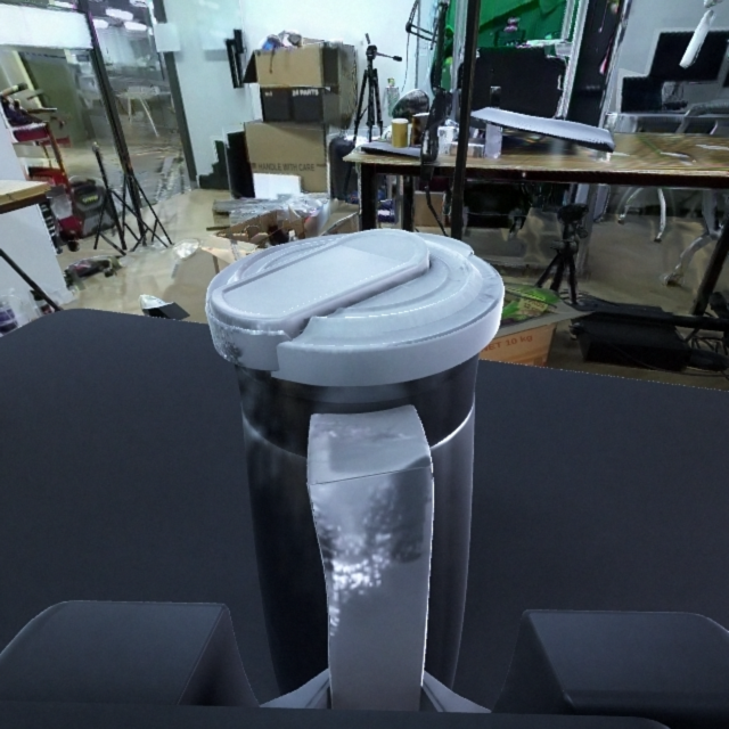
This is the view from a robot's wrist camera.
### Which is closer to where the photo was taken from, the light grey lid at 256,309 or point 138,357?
Closer: the light grey lid at 256,309

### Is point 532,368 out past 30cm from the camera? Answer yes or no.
yes

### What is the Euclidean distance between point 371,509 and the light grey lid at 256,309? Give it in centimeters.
I'd say 5.3cm.

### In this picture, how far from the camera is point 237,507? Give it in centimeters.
About 36.0cm.

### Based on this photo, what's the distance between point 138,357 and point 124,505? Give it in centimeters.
~24.3cm

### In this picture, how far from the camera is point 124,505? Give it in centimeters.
About 36.4cm from the camera.

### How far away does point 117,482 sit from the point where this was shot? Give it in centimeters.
38.4cm, roughly.

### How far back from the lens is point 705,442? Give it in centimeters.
About 41.5cm.

